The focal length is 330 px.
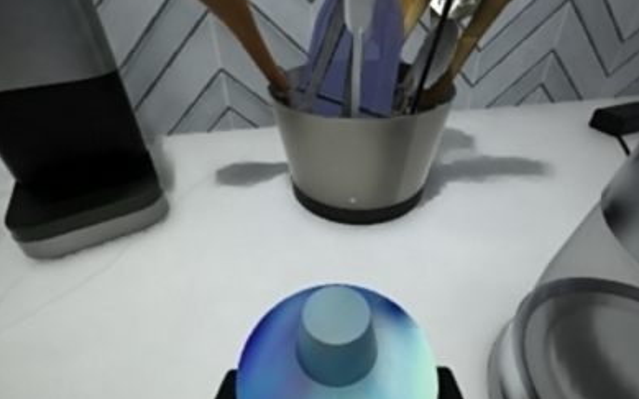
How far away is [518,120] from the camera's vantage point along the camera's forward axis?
583 millimetres

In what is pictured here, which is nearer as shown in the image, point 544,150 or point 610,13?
point 544,150

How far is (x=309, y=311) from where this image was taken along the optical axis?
9.1 centimetres

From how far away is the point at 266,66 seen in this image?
339 mm

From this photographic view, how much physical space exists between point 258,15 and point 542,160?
476mm

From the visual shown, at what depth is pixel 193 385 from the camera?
248 millimetres

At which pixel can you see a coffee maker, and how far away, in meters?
[36,61], 0.266 meters

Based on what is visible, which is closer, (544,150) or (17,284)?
(17,284)

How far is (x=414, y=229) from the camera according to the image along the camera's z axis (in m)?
0.365

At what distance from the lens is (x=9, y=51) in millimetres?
255

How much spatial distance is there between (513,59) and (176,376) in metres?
0.686

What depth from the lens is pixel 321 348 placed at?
0.085 metres

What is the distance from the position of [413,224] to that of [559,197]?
0.197 meters

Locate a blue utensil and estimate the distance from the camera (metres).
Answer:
(390,51), 0.298 metres

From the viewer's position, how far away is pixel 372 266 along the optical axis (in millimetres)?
325

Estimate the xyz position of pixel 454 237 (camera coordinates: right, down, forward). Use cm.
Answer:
(14.7, 4.0, 35.2)

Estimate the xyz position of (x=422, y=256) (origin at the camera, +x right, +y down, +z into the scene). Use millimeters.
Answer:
(106, 57, 332)

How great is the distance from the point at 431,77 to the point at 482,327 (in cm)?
22.7

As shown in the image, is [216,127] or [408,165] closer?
[408,165]
